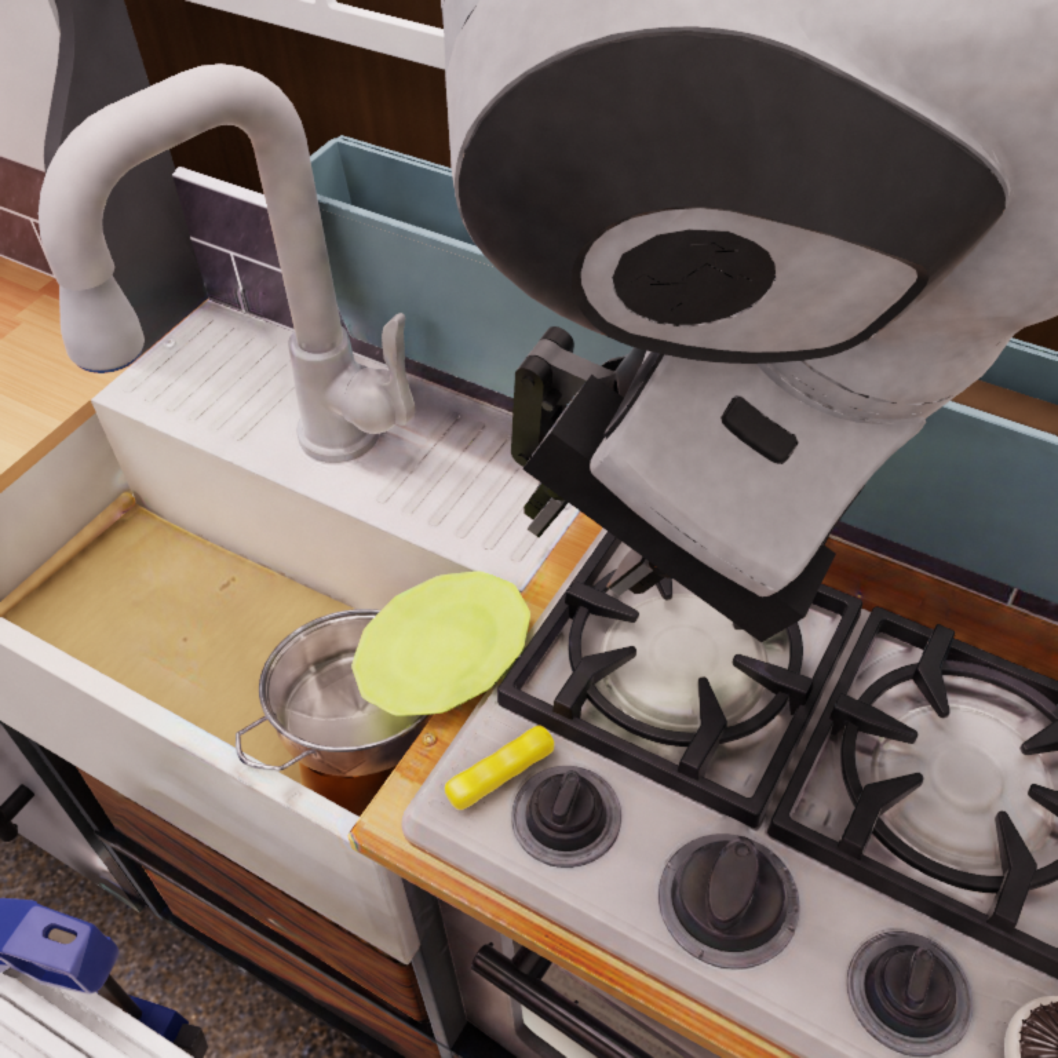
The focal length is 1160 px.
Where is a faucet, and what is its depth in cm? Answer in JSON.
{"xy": [94, 316], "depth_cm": 52.3}
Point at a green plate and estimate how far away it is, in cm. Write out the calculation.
Pixel: (415, 672)
Opposite edges: (358, 685), (524, 602)
Apparent size = √((524 - 358)² + (685 - 602)²) = 186 px
Actual size ≈ 9.5 cm
Distance = focal length · actual size / apparent size = 1160 · 9.5 / 186 = 59.2 cm
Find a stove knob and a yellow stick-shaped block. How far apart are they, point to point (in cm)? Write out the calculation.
Stove knob: at (573, 812), depth ≈ 51.0 cm
Yellow stick-shaped block: at (535, 740), depth ≈ 53.7 cm
Offset across the image ≈ 3.2 cm
Depth offset = 53.7 - 51.0 = 2.7 cm
Straight-line distance = √(offset across the image² + depth offset²) = √(3.2² + 2.7²) = 4.2 cm
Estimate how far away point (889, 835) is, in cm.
49.8
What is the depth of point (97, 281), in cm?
51.2
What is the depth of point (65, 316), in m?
0.525
